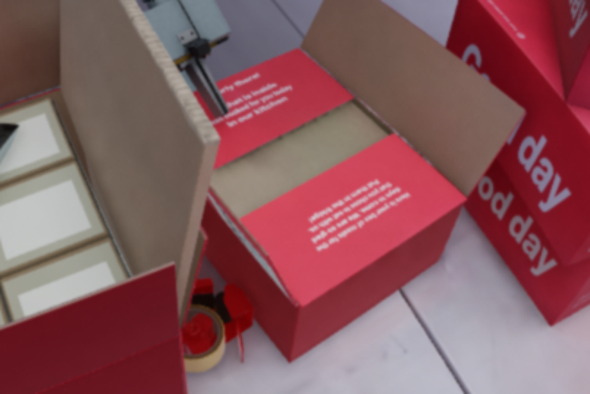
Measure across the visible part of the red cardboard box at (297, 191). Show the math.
Actual span ≈ 48.3 cm
Endpoints: (211, 264), (458, 57)
Apparent span = √((458 - 211)² + (264 - 57)²) = 322 px
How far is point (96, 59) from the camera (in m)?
0.634
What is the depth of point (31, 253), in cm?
67.3
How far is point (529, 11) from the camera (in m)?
0.880
